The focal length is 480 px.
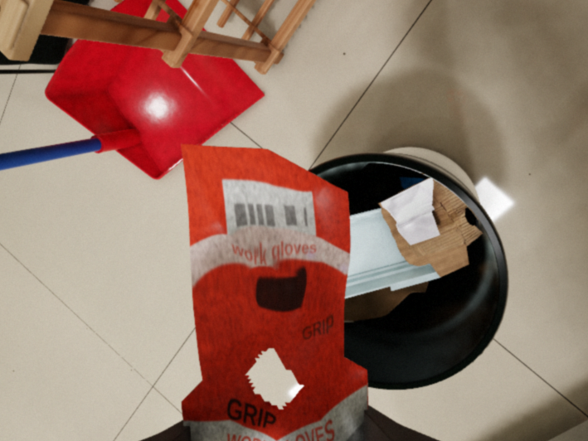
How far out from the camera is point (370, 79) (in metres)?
0.73

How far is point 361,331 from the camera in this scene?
63.3 centimetres

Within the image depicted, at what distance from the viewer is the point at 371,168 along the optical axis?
720 millimetres

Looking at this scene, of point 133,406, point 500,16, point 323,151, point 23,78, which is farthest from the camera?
point 133,406

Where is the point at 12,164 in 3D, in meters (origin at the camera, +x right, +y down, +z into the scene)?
(-0.387, -0.077, 0.661)

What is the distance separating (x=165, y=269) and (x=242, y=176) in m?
0.85

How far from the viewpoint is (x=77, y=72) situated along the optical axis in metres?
0.83

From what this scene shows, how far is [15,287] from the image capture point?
3.760ft

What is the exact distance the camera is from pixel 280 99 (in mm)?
785

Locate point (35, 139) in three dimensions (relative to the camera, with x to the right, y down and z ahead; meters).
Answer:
(-0.538, -0.168, 1.001)

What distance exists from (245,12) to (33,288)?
803mm

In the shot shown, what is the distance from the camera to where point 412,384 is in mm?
523

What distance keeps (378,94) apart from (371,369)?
0.40 m

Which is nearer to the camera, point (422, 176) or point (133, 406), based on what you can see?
point (422, 176)

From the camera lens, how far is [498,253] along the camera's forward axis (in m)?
0.45

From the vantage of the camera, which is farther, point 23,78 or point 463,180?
point 23,78

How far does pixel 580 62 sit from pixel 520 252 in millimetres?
272
